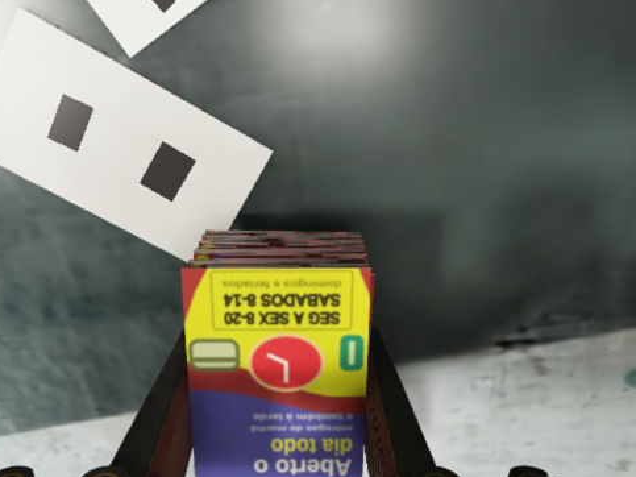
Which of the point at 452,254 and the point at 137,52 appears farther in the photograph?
the point at 452,254

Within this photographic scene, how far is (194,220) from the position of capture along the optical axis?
0.21m

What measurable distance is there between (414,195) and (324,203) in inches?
1.23

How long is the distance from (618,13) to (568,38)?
0.02 metres

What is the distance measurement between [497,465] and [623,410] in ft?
0.18

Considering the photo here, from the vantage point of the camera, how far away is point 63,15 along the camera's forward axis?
18.7 cm

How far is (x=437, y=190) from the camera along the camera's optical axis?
21.2 centimetres

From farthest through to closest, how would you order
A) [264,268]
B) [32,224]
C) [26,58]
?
[32,224], [26,58], [264,268]

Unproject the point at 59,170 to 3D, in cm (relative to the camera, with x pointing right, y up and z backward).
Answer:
(-8.7, 2.3, -20.1)

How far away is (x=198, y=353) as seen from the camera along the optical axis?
16.6cm

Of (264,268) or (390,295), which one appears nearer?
(264,268)

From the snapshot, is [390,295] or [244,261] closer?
[244,261]

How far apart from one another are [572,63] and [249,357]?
0.456 feet

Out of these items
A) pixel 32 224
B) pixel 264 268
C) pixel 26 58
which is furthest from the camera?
pixel 32 224

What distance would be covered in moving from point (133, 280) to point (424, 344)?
11.1cm

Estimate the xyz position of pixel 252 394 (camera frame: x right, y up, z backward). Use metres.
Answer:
(-0.019, -0.044, -0.171)

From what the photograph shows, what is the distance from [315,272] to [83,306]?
0.11 meters

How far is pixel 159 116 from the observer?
0.20m

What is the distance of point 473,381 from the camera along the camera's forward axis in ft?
0.78

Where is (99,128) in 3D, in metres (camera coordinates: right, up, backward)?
(-0.072, 0.036, -0.197)

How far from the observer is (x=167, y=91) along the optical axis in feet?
0.64

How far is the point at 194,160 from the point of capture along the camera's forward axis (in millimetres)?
202

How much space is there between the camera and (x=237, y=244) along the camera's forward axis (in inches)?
7.18
